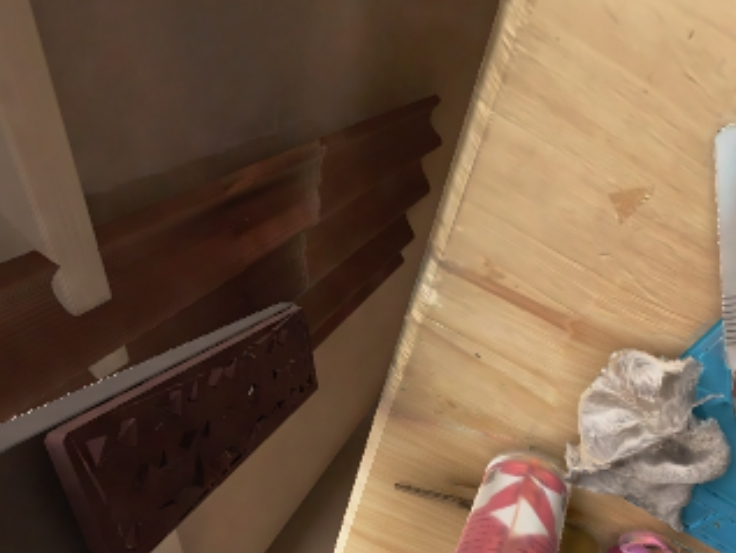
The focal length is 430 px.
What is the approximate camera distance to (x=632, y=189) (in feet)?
0.525

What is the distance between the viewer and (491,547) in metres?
0.192

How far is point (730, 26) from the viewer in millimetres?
129

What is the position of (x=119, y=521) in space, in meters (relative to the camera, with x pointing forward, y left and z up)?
(0.057, 0.028, -0.030)

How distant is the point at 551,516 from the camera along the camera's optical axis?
8.07 inches

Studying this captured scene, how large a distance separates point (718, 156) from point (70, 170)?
26.6 centimetres

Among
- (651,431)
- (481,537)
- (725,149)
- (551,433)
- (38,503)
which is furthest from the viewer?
(551,433)

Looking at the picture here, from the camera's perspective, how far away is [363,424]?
1303mm

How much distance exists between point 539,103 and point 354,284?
1.431ft

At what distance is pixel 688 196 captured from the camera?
149 mm

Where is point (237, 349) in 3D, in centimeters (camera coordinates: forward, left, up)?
(8.2, 1.9, -1.4)

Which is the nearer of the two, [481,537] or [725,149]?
[725,149]

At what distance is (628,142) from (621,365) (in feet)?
0.303

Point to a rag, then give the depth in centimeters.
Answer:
(635,407), 17.0 centimeters

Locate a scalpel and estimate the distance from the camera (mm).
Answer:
[732, 286], 144 mm

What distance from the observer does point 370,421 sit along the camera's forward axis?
1313mm

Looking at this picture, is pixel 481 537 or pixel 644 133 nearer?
pixel 644 133

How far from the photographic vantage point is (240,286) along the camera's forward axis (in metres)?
0.407

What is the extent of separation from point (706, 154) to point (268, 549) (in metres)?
1.139
